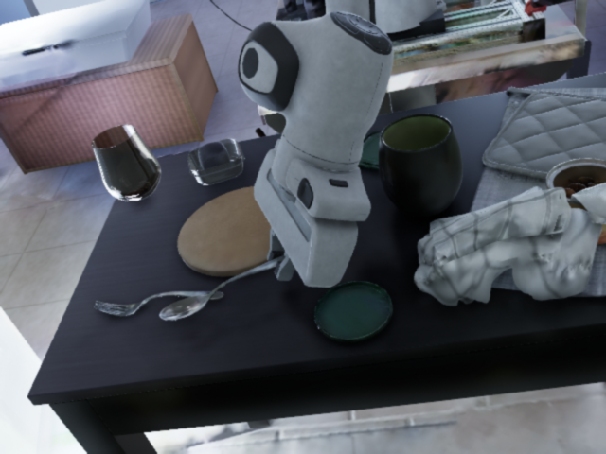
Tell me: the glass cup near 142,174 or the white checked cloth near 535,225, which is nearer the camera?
The white checked cloth
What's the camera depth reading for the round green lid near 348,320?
26.7 in
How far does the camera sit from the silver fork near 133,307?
30.7 in
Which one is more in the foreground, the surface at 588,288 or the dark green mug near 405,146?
The surface at 588,288
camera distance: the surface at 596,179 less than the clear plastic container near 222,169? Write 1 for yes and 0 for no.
1
